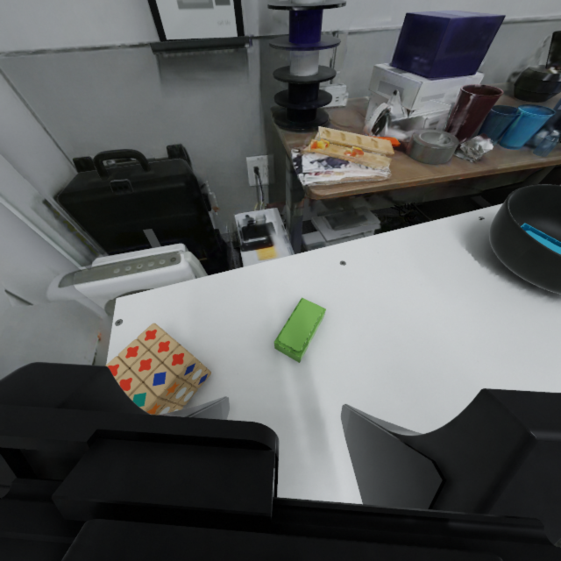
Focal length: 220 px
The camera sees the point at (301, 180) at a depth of fifty-five centimetres.
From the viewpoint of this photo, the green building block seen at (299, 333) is twenty-three centimetres away.
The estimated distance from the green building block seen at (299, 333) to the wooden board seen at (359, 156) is fifty-five centimetres.
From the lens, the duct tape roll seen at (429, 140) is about sixty-five centimetres away.
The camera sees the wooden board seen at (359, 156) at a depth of fifty-eight centimetres.
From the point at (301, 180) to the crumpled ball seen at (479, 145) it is forty-eight centimetres.
